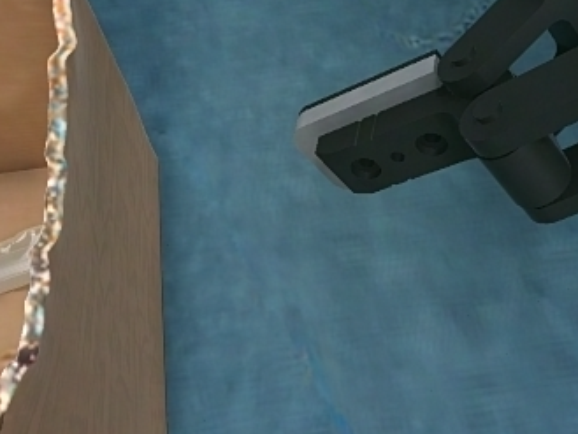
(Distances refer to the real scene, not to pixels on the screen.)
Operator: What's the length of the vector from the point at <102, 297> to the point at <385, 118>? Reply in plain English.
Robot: About 93 millimeters, straight-line.
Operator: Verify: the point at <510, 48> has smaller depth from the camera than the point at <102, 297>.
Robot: Yes.
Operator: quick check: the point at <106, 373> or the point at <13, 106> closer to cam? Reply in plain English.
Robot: It's the point at <106, 373>.
